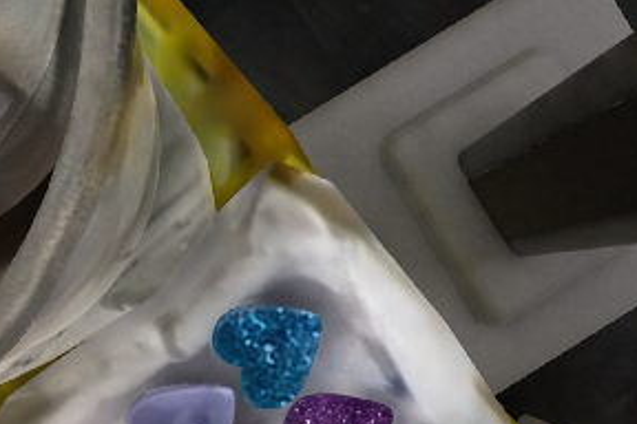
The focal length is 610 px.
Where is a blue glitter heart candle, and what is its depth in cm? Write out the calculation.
Pixel: (282, 343)
Edges: (267, 304), (267, 408)
Size in pixels = 408 − 304 = 104 px
True size ≈ 3.6 cm
Distance = focal length × true size / size in pixels = 610 × 3.6 / 104 = 21.1 cm
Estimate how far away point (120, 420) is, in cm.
21.6
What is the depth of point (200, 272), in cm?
20.1
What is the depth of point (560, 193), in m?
0.62
